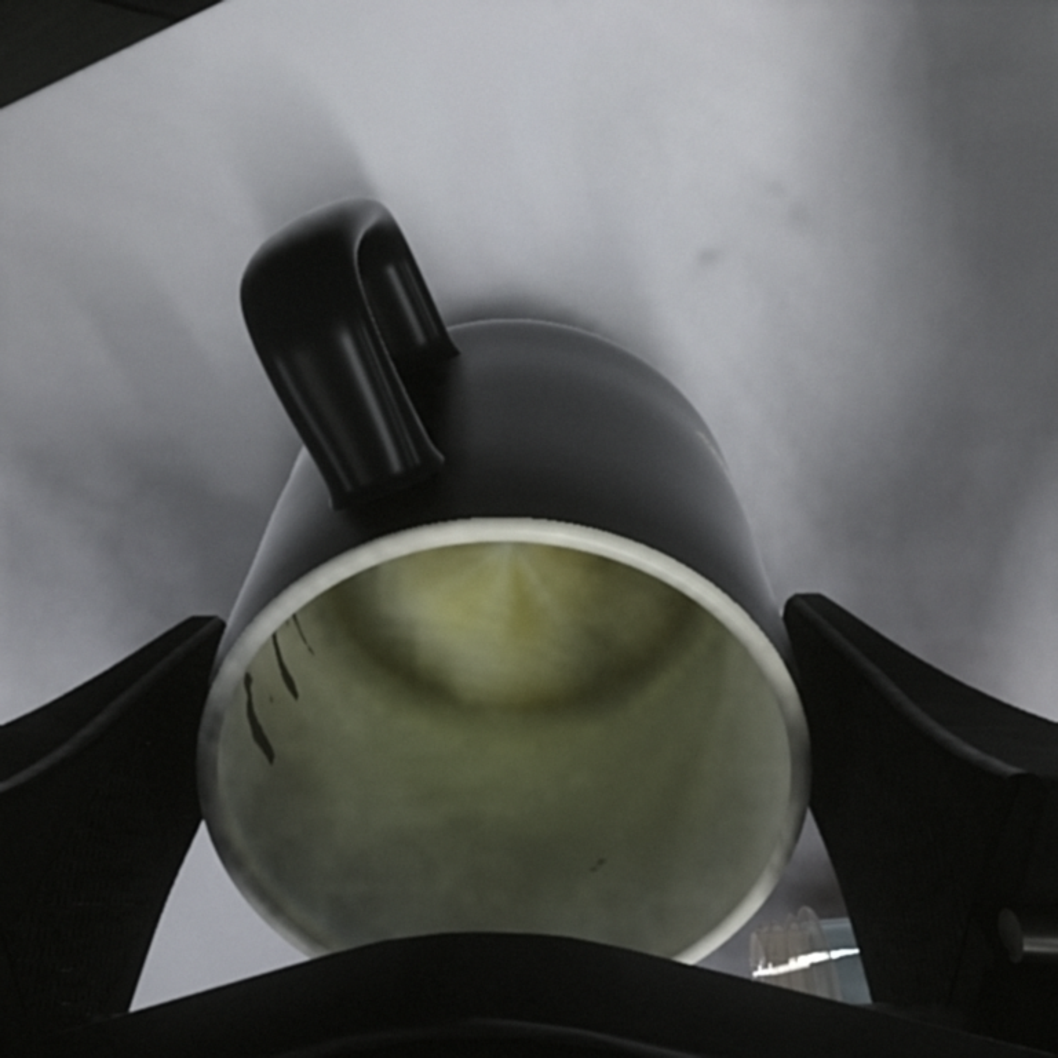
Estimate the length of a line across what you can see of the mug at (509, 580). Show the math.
Physical size ~ 6.9 cm
Endpoints: (248, 576), (769, 584)
Size in the image = sqrt((769 - 248)**2 + (584 - 576)**2) = 521 px
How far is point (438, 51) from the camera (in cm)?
18.4
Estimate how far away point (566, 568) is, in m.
0.201
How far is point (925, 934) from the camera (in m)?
0.101
